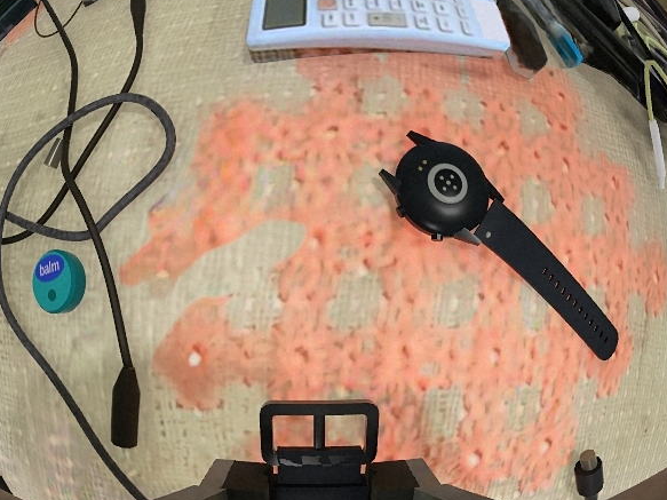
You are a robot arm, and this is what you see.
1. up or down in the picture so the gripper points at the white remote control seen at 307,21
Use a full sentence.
Seen from the hand camera, aiming at the white remote control seen at 307,21 calls for a shift up.
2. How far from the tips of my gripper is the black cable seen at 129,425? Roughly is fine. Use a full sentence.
Distance from the claw tips to the black cable seen at 129,425 is estimated at 10 centimeters.
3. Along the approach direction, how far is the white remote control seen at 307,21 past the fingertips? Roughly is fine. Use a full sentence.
The approach-axis offset between the TCP and the white remote control seen at 307,21 is 5 centimeters.
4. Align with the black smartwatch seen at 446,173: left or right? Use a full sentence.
To grasp the black smartwatch seen at 446,173, the jaws have to slide right.
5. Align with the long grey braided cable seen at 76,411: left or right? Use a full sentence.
Horizontally, the long grey braided cable seen at 76,411 is offset from the gripper to the left.
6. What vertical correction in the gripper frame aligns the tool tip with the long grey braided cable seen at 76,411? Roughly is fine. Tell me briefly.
Move the gripper 1 centimeter down.
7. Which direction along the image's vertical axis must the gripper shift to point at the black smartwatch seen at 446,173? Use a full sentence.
To point right at the black smartwatch seen at 446,173, the image-frame shift for the gripper is up.
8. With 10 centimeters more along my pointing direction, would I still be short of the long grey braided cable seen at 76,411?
no
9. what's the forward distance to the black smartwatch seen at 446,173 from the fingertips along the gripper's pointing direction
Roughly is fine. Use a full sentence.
The gripper's remaining advance to be level with the black smartwatch seen at 446,173 is 5 centimeters.
